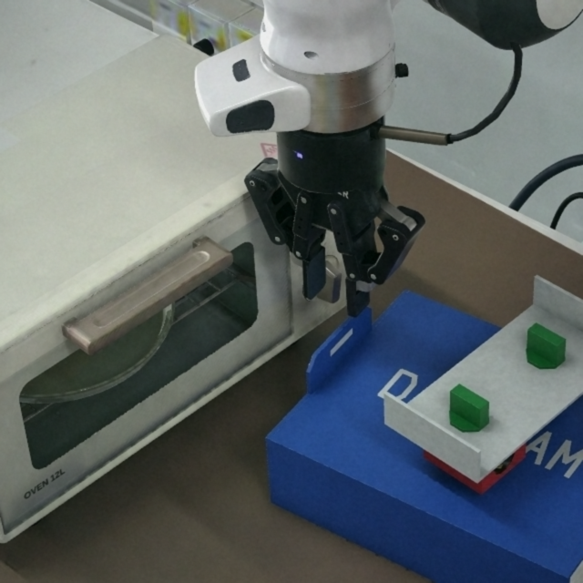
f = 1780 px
Q1. Would you say the spot at pixel x=480, y=160 or the spot at pixel x=250, y=401 is farther from the camera?
A1. The spot at pixel x=480, y=160.

Q2. Find the depth of the small green block at x=548, y=351. I need it in feet. Round it.
A2. 4 feet.

Q3. How far off is the spot at pixel x=199, y=542 from whoever took this picture? I need it in feet. Round it.
A3. 4 feet.

Q4. Tell me the distance from the viewpoint to the spot at pixel x=114, y=544. I need it in feet. Round it.
A4. 4 feet.

Q5. Taking the spot at pixel x=374, y=425 as the reference, how far behind it is the spot at pixel x=53, y=46 in depth? I need it in feet. Round it.
A5. 2 feet.

Q6. What's the z-distance of the spot at pixel x=485, y=417 from the camera? I need it in feet. Round it.
A6. 4 feet.

Q7. Could you tell me how far apart the spot at pixel x=480, y=160 and the spot at pixel x=374, y=425 really are? I need it in feet. Round it.
A7. 4 feet.

